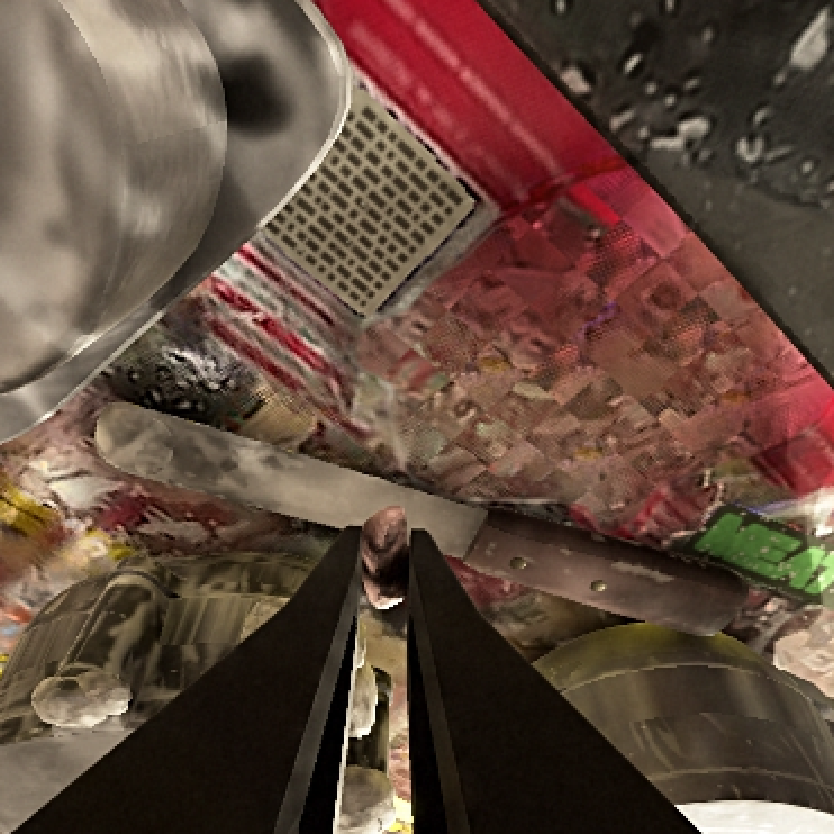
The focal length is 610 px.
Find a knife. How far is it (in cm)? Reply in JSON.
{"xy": [127, 446], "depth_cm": 17.0}
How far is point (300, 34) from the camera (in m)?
0.08
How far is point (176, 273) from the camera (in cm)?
10.3
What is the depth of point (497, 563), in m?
0.18
